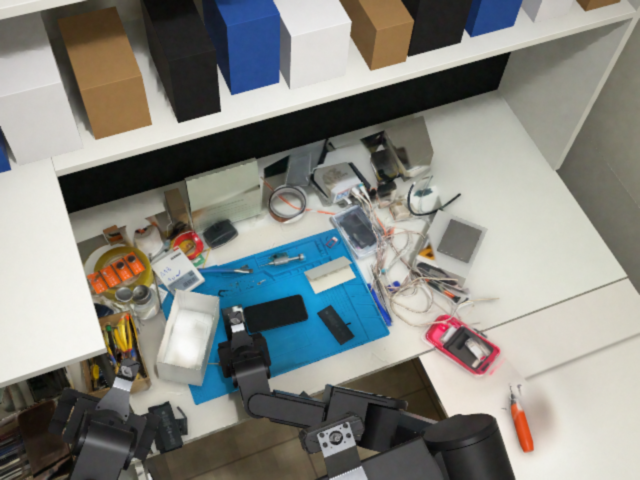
1. how long is the black phone screen located at (285, 305) actually, not in the image
1. 0.13m 2. 0.06m
1
2. Is the white box located at (188, 357) more than 0.3m wide, edge to edge?
1. Yes 2. No
2
3. Please report the distance between the lens and the brown tool box located at (113, 321).
1. 2.90m 2. 1.68m
2
